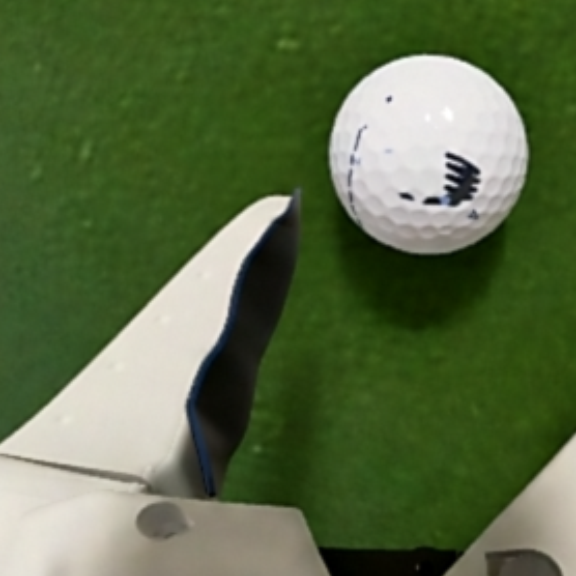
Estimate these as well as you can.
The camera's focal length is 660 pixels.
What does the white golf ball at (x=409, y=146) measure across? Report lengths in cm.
about 4.1 cm
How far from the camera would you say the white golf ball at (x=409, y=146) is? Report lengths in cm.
about 12.3 cm
